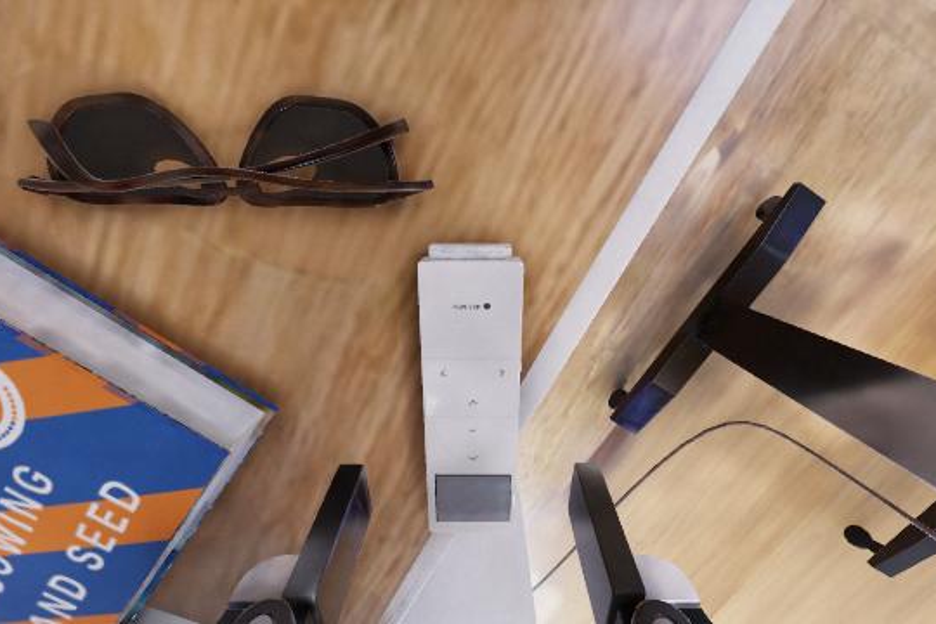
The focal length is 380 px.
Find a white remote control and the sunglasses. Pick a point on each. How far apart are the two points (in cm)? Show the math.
White remote control: at (482, 442), depth ≈ 16.5 cm
Sunglasses: at (91, 170), depth ≈ 14.6 cm
Gap in the image plane ≈ 18.9 cm
Depth gap = 16.5 - 14.6 = 1.9 cm
Distance = √(gap in the image plane² + depth gap²) = √(18.9² + 1.9²) = 19.0 cm
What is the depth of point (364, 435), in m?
0.181
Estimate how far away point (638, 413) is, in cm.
86.5
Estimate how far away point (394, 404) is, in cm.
17.7
